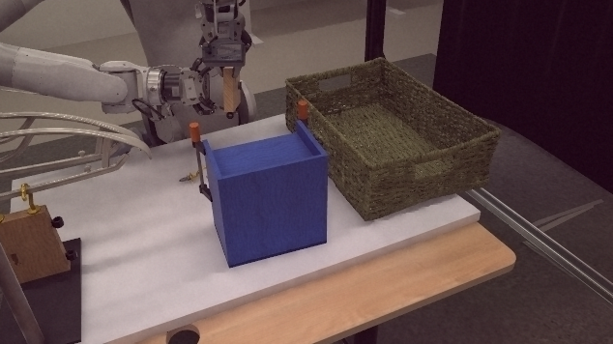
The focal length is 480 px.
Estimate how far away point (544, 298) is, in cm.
143.8
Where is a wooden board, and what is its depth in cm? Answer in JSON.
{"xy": [233, 83], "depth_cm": 91.3}
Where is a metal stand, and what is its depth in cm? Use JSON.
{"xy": [47, 304], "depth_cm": 74.0}
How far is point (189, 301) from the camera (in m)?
0.730
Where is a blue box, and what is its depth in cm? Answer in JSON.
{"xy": [268, 215], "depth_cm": 74.8}
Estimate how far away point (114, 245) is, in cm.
85.4
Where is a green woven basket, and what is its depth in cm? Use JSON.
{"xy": [355, 186], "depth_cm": 85.6}
